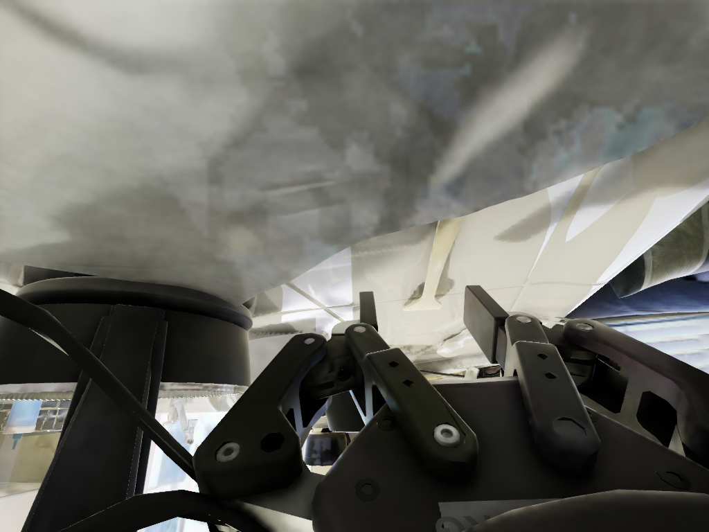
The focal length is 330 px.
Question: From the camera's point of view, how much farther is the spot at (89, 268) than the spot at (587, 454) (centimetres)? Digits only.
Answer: 9.6

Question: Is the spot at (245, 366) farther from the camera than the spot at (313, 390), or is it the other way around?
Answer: spot at (245, 366)

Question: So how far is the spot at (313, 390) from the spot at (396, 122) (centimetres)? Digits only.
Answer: 9.2

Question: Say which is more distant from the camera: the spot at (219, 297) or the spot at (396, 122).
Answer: spot at (219, 297)

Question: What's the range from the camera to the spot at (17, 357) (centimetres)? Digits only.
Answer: 15.6

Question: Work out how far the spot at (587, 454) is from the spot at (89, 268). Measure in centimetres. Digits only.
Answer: 20.2

